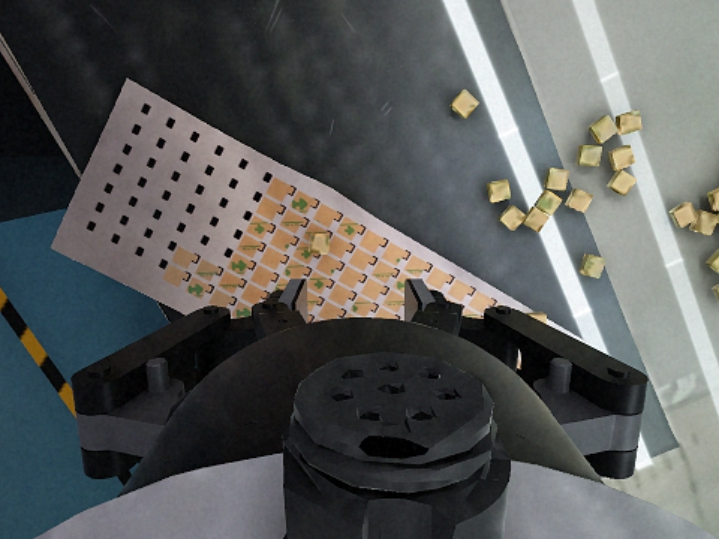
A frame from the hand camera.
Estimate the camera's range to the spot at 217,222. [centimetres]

about 27.4 cm

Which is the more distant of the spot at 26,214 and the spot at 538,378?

the spot at 26,214

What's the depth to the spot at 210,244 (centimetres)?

about 27.7 cm

